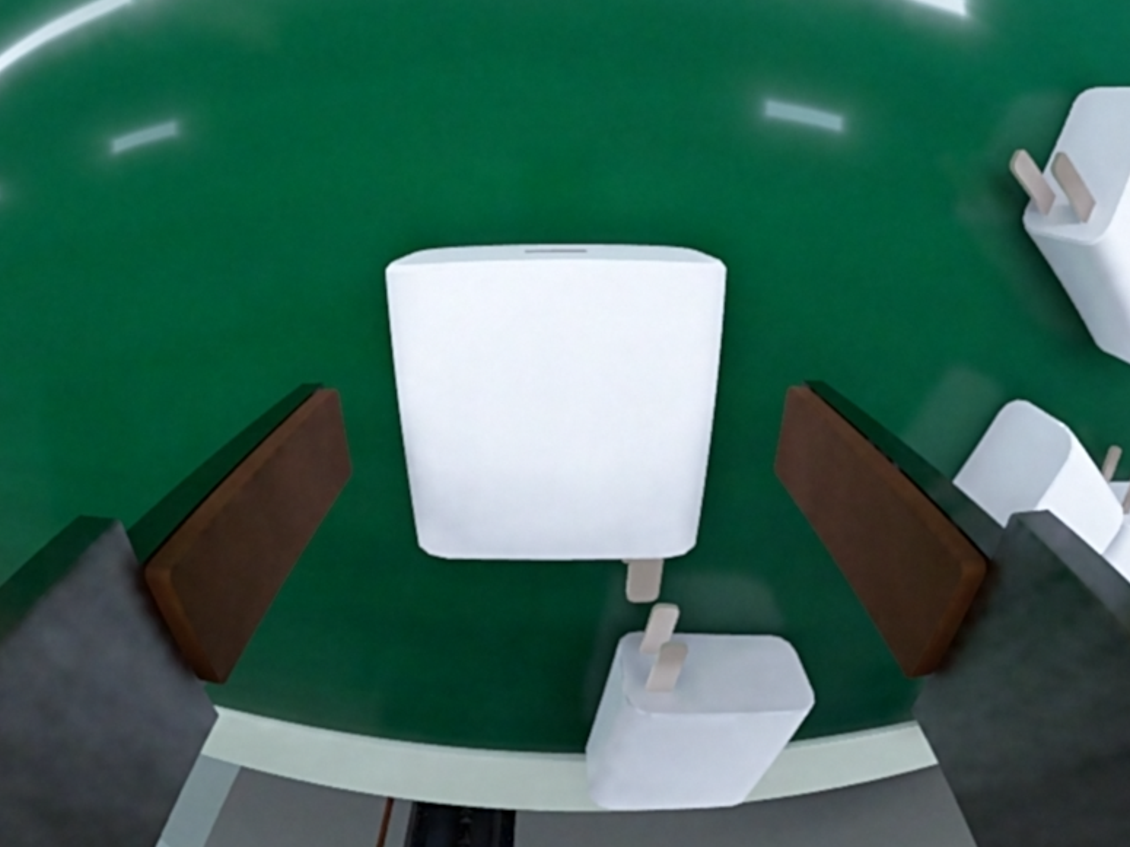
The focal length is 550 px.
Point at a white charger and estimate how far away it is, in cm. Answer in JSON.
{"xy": [543, 436], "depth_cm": 8.2}
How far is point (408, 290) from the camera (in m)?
0.073
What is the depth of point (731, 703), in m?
0.115
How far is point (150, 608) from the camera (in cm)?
3.9
